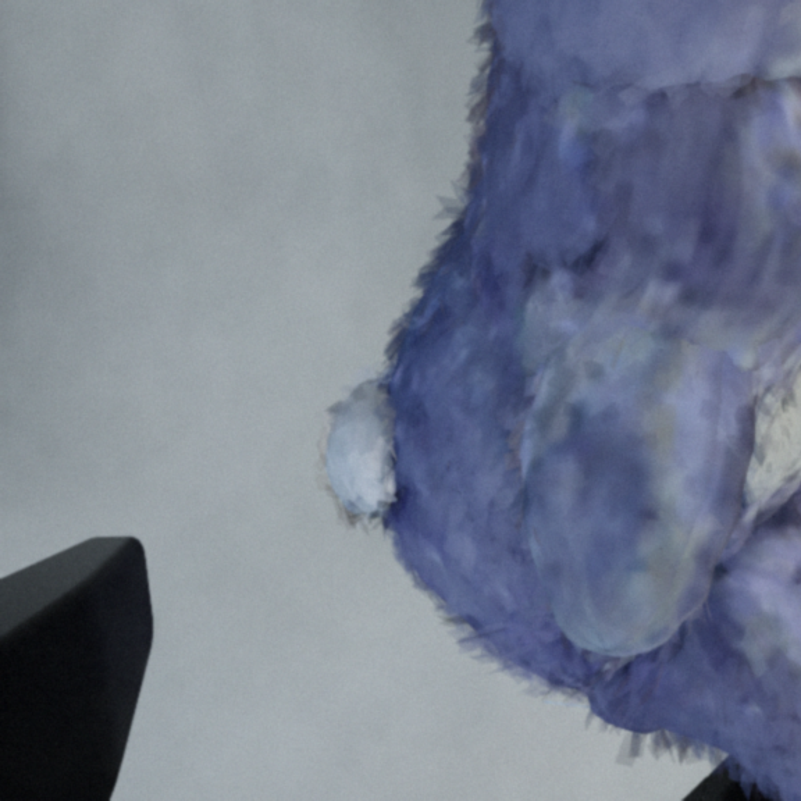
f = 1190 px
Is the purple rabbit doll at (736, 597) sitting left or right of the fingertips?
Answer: right
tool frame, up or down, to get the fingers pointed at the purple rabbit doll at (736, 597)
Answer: down
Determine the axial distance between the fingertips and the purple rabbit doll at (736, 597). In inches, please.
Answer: 4.8in
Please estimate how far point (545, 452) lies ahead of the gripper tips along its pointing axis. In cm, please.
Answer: 11.2cm
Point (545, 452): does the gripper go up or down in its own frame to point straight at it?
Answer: down
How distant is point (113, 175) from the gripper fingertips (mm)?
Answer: 284mm
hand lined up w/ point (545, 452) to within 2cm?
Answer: no
